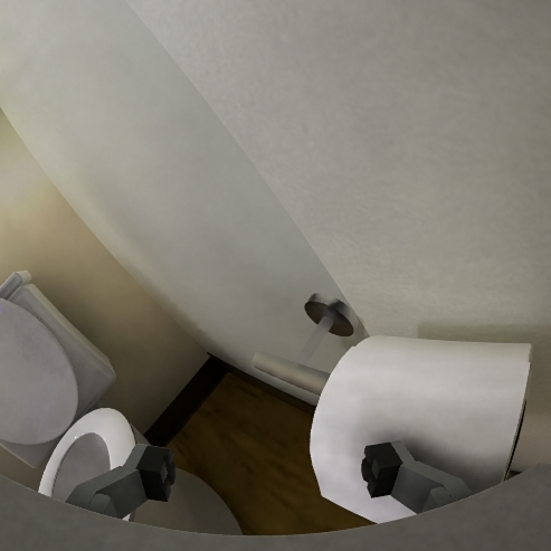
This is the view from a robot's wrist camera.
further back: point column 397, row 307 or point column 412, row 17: point column 397, row 307
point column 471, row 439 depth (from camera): 94 millimetres
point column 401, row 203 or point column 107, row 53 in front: point column 401, row 203
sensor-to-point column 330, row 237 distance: 196 millimetres
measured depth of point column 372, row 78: 100 millimetres
